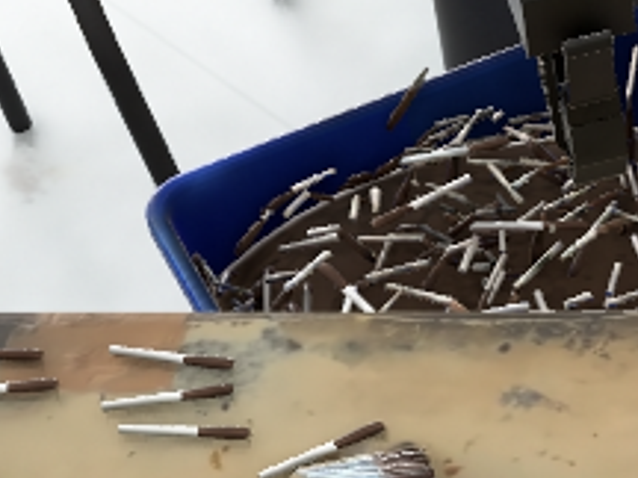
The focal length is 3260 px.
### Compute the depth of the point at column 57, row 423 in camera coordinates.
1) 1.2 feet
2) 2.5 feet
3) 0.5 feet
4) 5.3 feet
4

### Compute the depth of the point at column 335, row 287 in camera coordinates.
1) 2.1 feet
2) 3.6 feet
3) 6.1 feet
3

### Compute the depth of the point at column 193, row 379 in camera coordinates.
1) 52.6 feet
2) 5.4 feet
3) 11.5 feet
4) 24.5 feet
2

